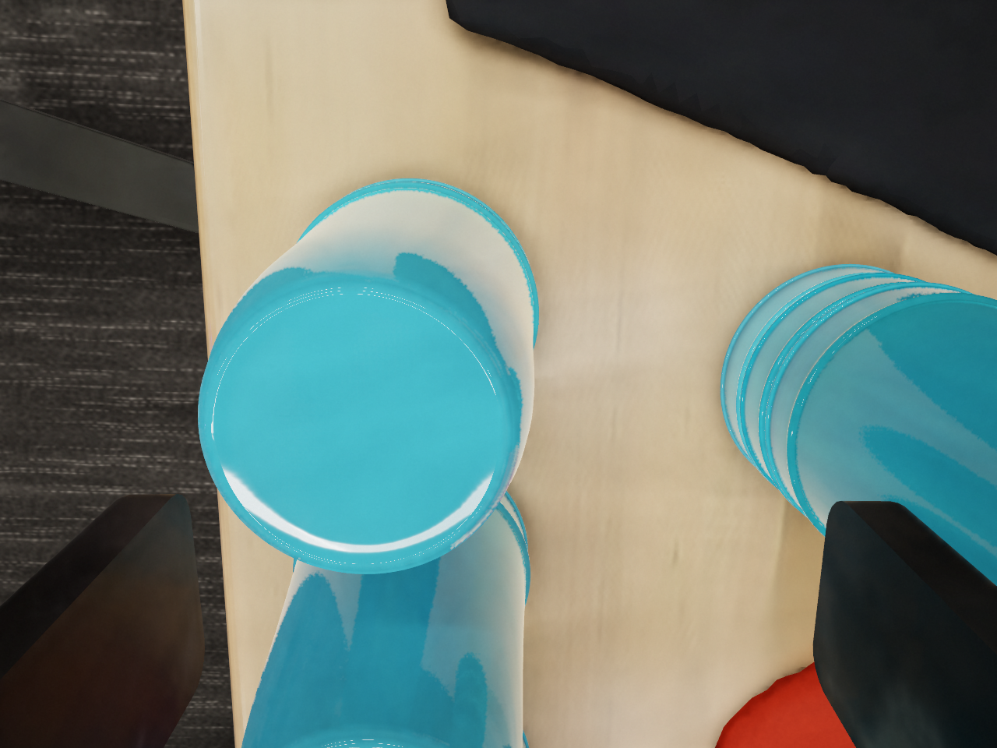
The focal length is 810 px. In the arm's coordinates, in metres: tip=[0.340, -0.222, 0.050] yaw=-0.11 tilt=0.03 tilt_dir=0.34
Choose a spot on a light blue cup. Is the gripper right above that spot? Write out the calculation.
Light blue cup: at (431, 402)
Where the gripper would land: (500, 440)
Offset right in the picture ≈ -0.011 m
Offset up in the picture ≈ 0.006 m
Picture right, in the arm's axes = (cos(yaw), sin(yaw)) = (cos(-0.11), sin(-0.11)) = (0.994, -0.110)
Picture up, in the arm's axes = (-sin(yaw), cos(yaw)) = (0.110, 0.994)
Move = offset right × picture right + offset up × picture up = -0.011 × (0.994, -0.110) + 0.006 × (0.110, 0.994) = (-0.010, 0.007) m
Goal = tip + move = (0.340, -0.222) + (-0.010, 0.007) = (0.330, -0.215) m
Distance to move = √((-0.010)² + 0.007²) = 0.012 m
Lined up (within 0.02 m)? 0.012 < 0.02, so yes
